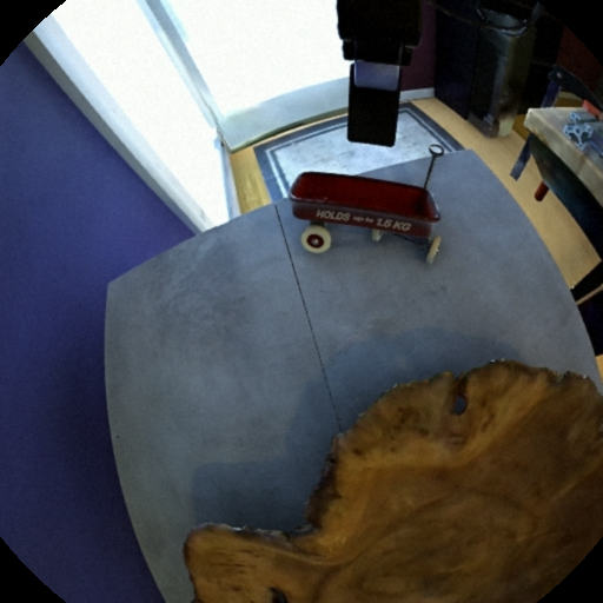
The distance from the red toy wagon located at (332, 203) to pixel (239, 551) is 22.1 cm.
Pixel (356, 234) appears at a camera distance of 20.2 cm.
Given pixel (243, 402) and pixel (239, 551), the farther one from the lens is pixel (243, 402).
